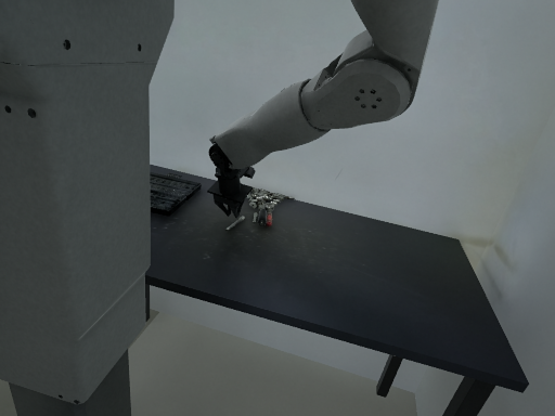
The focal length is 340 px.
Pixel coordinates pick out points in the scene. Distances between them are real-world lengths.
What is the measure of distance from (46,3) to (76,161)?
12.8 cm

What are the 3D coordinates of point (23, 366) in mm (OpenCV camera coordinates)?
(-321, 200, 432)

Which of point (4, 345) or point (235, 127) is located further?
point (235, 127)

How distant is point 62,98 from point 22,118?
0.122 feet

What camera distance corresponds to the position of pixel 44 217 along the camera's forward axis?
1.065 ft

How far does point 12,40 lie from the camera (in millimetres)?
235

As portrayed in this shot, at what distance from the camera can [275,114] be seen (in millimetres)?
596

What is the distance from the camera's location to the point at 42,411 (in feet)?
1.63

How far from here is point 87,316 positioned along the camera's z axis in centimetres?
39.1

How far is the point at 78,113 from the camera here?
0.31 meters

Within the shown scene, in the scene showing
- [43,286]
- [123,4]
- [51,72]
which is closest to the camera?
[51,72]

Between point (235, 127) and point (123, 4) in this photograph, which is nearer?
point (123, 4)

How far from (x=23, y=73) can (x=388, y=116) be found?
0.42 meters

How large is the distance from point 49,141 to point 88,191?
67mm

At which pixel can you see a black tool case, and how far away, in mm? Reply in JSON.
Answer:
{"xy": [177, 194], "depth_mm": 1085}

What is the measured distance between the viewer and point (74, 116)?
0.30 m

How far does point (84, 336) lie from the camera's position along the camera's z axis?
41.0 cm

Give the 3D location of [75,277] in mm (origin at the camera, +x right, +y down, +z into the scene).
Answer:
(-211, 73, 357)
